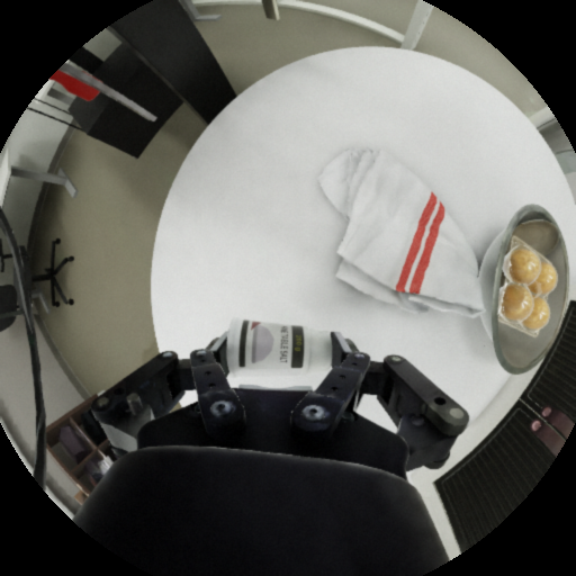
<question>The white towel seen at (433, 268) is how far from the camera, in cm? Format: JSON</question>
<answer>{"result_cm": 17}</answer>
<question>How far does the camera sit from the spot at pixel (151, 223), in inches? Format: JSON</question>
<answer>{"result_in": 41}</answer>
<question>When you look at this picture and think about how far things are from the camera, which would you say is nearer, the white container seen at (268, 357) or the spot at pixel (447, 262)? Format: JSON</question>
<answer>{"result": "white container seen at (268, 357)"}</answer>
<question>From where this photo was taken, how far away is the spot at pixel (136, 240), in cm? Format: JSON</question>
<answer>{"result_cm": 105}</answer>
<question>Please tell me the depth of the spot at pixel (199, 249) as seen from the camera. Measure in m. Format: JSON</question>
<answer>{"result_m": 0.25}</answer>
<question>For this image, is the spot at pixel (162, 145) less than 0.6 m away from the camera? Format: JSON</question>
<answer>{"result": false}</answer>
